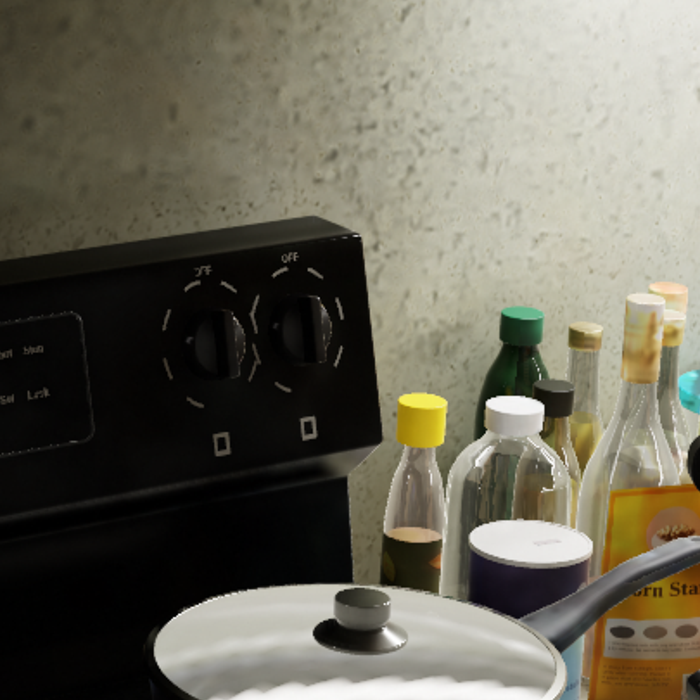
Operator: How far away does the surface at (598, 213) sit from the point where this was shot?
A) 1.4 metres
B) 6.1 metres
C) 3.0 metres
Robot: C) 3.0 metres
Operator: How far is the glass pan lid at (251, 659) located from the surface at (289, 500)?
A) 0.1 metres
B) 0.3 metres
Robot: B) 0.3 metres
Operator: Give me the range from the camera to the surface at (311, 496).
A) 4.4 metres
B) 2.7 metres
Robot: B) 2.7 metres
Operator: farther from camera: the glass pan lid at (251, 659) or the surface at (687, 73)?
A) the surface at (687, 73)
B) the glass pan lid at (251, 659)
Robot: A) the surface at (687, 73)
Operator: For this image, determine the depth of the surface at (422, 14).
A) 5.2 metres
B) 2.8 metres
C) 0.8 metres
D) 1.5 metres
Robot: B) 2.8 metres
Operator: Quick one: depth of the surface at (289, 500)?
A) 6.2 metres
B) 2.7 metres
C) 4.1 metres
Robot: B) 2.7 metres
